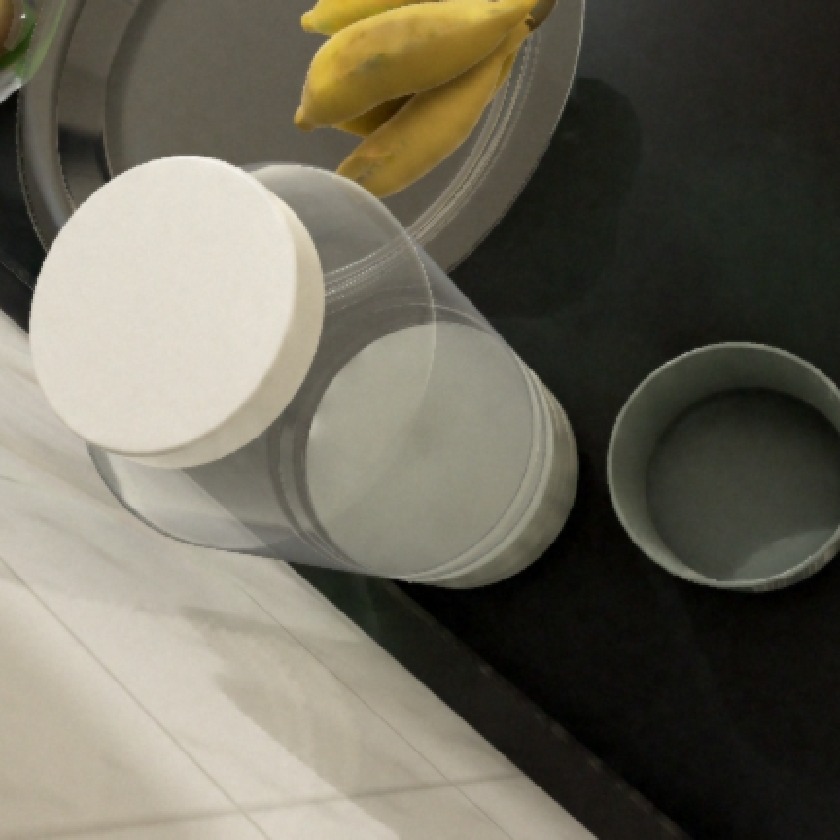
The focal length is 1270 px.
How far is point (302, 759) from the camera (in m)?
0.380
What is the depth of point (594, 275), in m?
0.610
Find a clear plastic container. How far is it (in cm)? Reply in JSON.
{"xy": [461, 438], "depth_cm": 42.3}
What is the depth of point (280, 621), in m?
0.507
